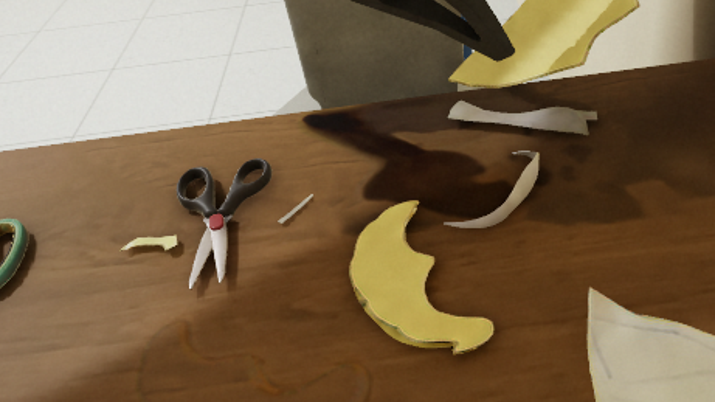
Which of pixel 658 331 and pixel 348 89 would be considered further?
pixel 348 89

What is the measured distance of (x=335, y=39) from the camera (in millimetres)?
678

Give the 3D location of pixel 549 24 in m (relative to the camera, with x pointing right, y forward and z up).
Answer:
(0.109, 0.338, 0.101)

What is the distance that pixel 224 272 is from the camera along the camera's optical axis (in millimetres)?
430

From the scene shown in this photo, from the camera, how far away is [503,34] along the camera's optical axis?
26.5cm

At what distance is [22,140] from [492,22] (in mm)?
2014

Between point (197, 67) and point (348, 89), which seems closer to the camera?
point (348, 89)

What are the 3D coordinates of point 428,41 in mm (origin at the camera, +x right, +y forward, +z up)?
(81, 684, 179)

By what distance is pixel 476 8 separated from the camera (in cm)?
25.4

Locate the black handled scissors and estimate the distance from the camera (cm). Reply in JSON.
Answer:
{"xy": [214, 228], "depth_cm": 46.1}

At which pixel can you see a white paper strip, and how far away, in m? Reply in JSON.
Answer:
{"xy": [549, 117], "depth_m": 0.494}

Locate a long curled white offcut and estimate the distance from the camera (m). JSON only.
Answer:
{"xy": [523, 191], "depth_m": 0.438}

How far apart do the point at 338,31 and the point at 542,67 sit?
397 millimetres

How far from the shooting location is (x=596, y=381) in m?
0.255

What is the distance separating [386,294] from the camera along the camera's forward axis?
15.42 inches

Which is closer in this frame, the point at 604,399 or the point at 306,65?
the point at 604,399

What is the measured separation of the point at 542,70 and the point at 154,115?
182.1 cm

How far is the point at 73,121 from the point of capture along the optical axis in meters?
2.025

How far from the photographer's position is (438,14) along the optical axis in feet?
0.915

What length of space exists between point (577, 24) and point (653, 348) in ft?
0.562
